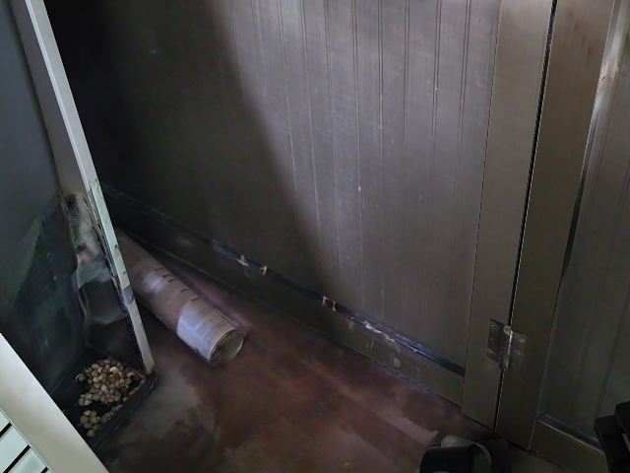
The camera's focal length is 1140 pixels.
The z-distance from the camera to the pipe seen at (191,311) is 1.59 m.
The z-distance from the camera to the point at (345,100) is 1.24 m.
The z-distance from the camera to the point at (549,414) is 1.42 m.
